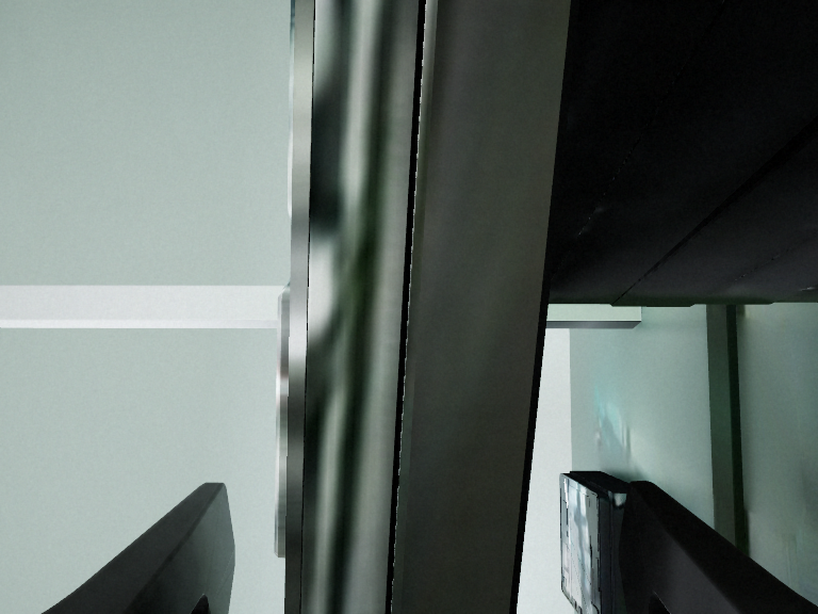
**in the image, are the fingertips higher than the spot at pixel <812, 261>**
no

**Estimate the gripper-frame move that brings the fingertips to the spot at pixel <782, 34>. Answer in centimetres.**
4.7 centimeters right, 5.9 centimeters up, 2.7 centimeters forward

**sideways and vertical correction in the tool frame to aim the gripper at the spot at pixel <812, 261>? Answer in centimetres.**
10.3 centimeters right, 1.6 centimeters down

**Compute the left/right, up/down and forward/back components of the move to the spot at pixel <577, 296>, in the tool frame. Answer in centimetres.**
5.1 centimeters right, 4.7 centimeters down, 15.0 centimeters forward

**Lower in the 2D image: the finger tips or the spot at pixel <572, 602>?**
the spot at pixel <572, 602>

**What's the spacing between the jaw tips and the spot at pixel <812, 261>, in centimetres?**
15.3 centimeters

